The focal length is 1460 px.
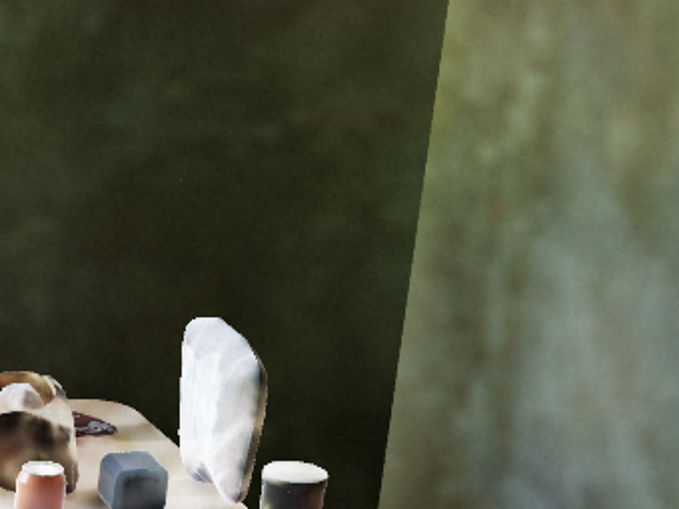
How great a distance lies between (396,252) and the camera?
305.4cm

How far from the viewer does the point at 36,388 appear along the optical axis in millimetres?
2376

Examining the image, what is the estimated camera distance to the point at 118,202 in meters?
2.740

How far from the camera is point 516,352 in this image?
274.6cm

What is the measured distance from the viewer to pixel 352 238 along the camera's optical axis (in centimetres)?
299.7

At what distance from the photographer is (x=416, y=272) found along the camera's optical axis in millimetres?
3063

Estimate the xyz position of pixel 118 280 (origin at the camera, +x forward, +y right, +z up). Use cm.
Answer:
(277.4, -42.2, -5.0)

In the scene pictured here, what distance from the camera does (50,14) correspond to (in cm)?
260.2

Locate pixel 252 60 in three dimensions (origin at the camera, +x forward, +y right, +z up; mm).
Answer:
(2807, -168, 375)

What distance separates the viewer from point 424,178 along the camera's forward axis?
119.95 inches
